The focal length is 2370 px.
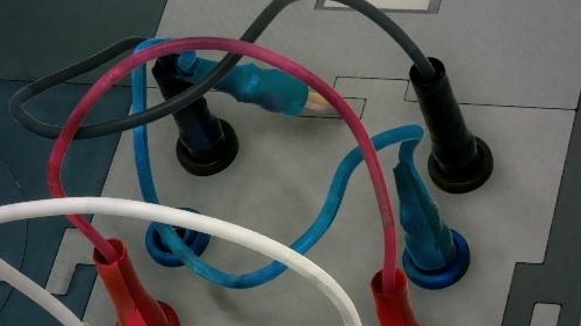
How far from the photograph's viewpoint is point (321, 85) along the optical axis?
42.6 centimetres

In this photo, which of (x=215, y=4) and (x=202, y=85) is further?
(x=215, y=4)

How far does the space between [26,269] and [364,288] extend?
0.249 feet

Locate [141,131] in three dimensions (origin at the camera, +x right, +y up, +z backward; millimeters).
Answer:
(-29, 6, -464)

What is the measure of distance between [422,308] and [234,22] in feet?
0.30

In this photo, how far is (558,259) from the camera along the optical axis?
47.1 centimetres

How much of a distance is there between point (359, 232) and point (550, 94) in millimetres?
50

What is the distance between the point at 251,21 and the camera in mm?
528

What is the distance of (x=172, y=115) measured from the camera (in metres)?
0.50

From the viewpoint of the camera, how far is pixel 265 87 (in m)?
0.49

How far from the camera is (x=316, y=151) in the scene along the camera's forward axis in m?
0.50

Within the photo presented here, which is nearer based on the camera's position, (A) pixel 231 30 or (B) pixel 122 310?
(B) pixel 122 310

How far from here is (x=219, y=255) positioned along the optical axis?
0.49 meters

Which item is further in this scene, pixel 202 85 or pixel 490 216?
pixel 490 216

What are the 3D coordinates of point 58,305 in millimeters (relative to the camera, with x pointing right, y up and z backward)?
(-44, -27, -447)

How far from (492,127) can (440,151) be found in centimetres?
1.9

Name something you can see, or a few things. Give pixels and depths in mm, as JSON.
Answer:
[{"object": "red cable", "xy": [92, 95], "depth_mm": 429}, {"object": "white cable", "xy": [103, 209], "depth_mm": 395}, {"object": "blue cable", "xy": [231, 282], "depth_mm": 460}]

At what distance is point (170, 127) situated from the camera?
1.696 feet
